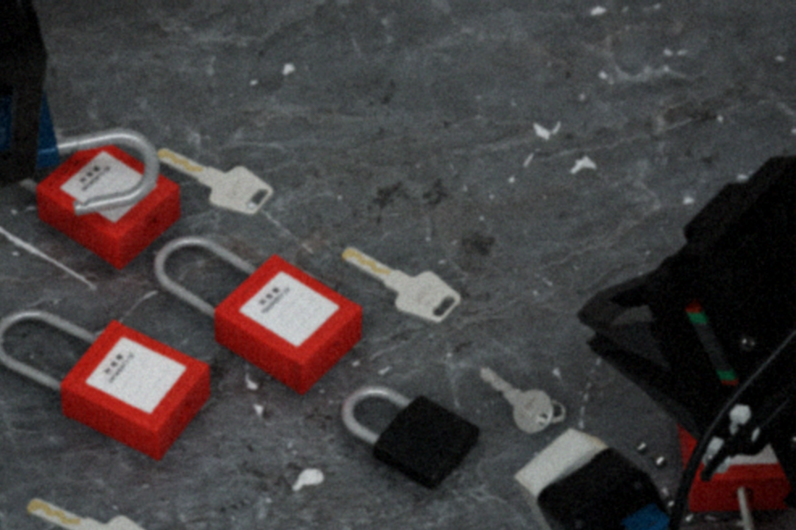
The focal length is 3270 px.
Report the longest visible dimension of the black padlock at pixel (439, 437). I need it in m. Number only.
0.05
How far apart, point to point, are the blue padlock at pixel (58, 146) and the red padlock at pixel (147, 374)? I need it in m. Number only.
0.09
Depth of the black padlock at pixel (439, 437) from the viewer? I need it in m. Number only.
1.25
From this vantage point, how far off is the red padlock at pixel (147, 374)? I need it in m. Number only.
1.26
